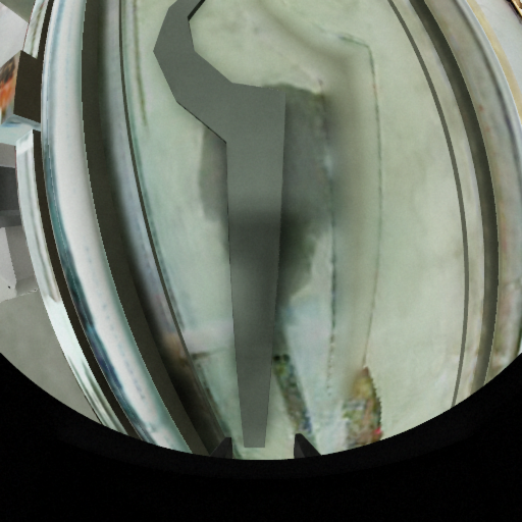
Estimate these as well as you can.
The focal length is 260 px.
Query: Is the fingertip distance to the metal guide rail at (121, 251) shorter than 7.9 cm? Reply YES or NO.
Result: NO.
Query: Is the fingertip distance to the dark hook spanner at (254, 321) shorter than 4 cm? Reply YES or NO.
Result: NO.
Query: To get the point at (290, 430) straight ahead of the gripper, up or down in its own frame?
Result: Down.
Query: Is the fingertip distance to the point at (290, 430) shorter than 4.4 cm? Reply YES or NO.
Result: NO.
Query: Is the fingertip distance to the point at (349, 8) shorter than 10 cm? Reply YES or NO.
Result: NO.
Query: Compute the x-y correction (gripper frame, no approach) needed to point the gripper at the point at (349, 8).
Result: Right 5.8 cm and up 25.8 cm.
